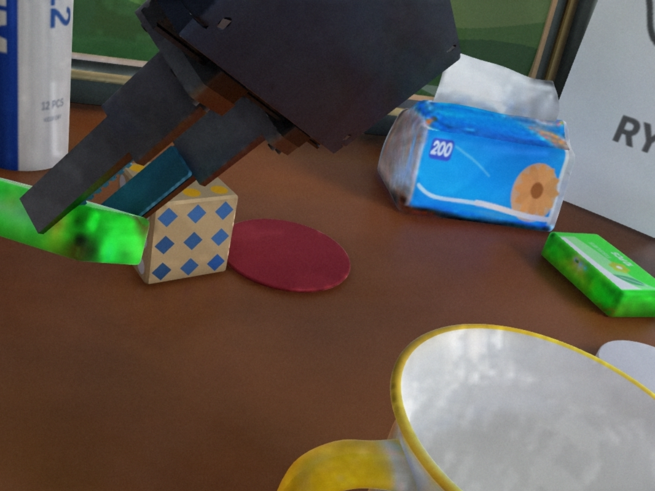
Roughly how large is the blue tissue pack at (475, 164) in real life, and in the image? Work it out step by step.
Physical size ~ 15.5 cm
Endpoints: (381, 150), (569, 179)
Size in pixels = sqrt((569 - 381)**2 + (179 - 150)**2) = 190 px
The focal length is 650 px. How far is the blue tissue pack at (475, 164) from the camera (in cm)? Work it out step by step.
Depth = focal length * physical size / size in pixels = 650 * 15.5 / 190 = 53.0 cm
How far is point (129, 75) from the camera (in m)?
0.618
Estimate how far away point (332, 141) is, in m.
0.300
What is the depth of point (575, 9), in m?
0.670
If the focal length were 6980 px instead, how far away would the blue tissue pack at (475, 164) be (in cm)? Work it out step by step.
Depth = focal length * physical size / size in pixels = 6980 * 15.5 / 190 = 569.4 cm
